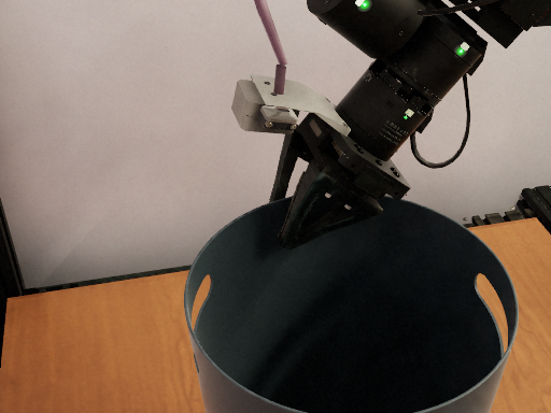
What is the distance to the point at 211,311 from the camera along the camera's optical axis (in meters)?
0.574

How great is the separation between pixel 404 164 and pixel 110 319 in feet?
1.443

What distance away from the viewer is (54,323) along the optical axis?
89.3 centimetres

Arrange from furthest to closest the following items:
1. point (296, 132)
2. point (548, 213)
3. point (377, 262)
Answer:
1. point (548, 213)
2. point (377, 262)
3. point (296, 132)

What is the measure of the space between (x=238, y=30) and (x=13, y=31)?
0.810ft

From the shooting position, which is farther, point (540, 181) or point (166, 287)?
point (540, 181)

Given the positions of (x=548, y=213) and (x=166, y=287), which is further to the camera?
(x=548, y=213)

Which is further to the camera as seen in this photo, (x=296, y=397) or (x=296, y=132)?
(x=296, y=397)

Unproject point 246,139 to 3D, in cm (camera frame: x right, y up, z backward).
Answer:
(-3.6, 8.5, -95.0)

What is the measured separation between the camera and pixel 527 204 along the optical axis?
1.095 m

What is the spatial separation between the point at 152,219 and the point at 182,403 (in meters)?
0.284

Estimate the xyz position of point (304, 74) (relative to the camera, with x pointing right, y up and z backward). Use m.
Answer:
(0.035, 0.161, -0.914)

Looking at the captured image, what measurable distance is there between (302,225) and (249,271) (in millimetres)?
58

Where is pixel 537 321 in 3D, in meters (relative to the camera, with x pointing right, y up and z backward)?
(0.308, -0.135, -0.881)

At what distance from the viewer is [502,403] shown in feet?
2.577

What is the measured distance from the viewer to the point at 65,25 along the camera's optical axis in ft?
2.687

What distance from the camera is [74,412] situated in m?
0.787

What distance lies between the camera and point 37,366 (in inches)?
33.03

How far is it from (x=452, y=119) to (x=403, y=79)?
0.482 m

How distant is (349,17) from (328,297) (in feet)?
0.863

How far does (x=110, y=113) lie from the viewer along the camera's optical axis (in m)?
0.891

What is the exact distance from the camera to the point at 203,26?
2.795 feet

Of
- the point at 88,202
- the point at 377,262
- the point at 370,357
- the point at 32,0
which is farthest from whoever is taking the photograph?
the point at 88,202
